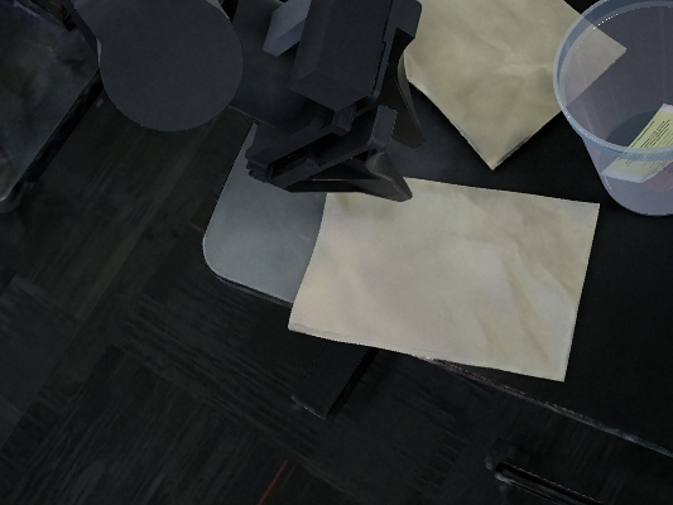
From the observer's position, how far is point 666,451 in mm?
583

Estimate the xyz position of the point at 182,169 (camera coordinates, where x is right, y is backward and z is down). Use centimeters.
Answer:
(-26.7, -194.4, -14.3)

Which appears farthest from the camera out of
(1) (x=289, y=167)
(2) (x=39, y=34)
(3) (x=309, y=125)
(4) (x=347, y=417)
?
(4) (x=347, y=417)

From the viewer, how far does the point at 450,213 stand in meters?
0.663

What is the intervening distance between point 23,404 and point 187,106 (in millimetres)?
1534

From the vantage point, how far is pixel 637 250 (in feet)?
2.044

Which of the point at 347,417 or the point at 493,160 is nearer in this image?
the point at 493,160

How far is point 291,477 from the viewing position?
1691 mm

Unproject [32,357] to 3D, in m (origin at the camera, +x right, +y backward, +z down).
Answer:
(-0.517, -1.909, 0.179)

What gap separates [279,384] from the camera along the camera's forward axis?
5.738 feet

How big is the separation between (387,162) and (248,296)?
1257mm

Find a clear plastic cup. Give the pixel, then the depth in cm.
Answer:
(642, 56), 60.1 cm

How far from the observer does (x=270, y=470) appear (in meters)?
1.705

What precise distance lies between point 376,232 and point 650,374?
181 millimetres

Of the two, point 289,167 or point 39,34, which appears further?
point 39,34

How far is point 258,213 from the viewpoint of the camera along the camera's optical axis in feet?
2.318

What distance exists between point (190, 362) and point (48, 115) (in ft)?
3.366

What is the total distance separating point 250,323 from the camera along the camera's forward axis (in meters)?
1.801
